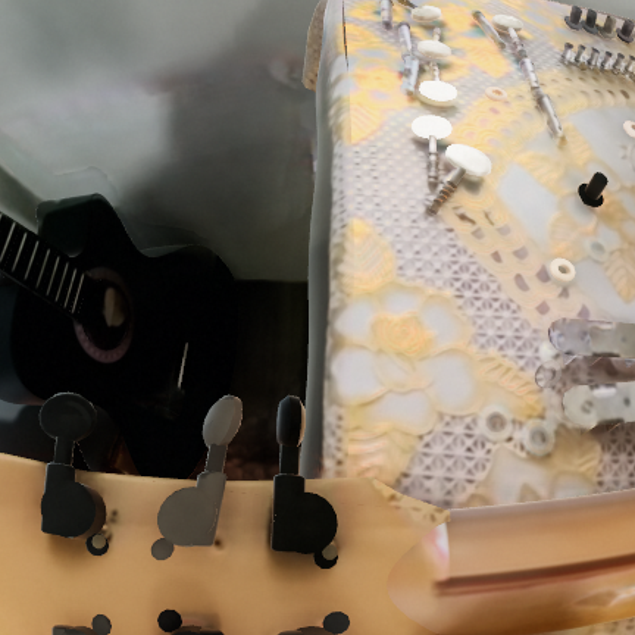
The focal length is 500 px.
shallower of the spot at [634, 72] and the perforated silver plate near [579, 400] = the perforated silver plate near [579, 400]
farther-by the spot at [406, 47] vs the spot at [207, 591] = 13.5cm
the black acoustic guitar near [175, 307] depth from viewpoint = 73.6cm
